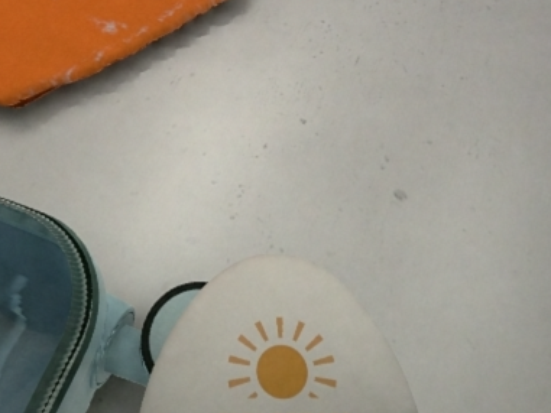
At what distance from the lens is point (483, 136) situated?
31.9 cm

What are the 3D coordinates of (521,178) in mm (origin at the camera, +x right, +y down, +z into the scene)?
(163, -19, 308)

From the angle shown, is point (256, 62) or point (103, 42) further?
point (256, 62)

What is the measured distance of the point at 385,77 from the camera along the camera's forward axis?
0.335 metres

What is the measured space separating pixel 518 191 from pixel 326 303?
25.6 cm

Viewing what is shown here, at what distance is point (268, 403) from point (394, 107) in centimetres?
27.7

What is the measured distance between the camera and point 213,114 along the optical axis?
1.022ft

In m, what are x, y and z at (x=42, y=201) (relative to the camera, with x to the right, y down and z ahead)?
(-0.154, -0.003, 0.276)

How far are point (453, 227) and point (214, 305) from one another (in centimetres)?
23.2

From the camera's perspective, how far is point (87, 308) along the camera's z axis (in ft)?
0.464

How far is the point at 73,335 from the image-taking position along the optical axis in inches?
5.38

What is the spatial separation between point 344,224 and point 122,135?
164 mm

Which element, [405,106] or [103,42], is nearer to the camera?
[103,42]

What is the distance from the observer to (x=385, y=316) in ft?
0.867

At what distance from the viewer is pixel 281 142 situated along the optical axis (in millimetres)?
306

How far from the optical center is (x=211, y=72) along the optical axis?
0.326 m

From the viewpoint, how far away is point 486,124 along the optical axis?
32.3 cm

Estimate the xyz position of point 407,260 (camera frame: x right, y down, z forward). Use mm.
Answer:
(80, 34, 279)

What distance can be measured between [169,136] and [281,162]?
80 mm

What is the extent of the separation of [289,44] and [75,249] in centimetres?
25.2
